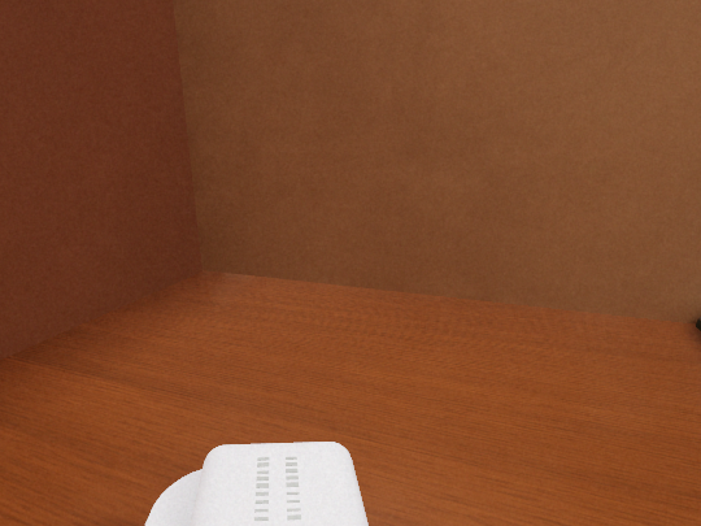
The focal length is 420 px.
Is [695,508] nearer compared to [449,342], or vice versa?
[695,508]

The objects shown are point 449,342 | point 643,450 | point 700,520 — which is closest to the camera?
point 700,520

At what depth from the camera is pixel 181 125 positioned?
473 millimetres

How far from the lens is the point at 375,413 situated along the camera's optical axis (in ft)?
0.76

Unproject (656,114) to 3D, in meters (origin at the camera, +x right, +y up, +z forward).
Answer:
(0.210, 0.094, 0.377)

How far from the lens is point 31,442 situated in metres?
0.18

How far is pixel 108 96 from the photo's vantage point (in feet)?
1.23

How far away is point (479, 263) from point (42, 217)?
37.9cm

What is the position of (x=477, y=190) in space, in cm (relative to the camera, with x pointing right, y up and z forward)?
(10.2, 5.3, 41.8)

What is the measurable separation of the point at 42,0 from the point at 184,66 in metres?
0.16

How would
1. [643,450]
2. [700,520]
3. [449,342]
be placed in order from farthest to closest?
[449,342] > [643,450] > [700,520]

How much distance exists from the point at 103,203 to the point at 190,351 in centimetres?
17.1

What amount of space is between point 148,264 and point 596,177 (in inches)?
16.02

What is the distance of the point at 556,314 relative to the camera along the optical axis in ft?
1.32

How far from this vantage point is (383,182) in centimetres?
43.9

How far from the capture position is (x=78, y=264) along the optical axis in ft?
1.11

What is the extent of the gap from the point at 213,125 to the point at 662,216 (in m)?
0.41

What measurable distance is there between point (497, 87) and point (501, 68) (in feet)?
0.04

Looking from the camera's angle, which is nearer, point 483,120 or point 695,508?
point 695,508

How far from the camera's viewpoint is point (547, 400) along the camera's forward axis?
0.26m

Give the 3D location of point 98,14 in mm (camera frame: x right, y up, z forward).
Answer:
(-214, 196, 366)

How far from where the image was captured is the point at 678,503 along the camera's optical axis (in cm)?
18.4
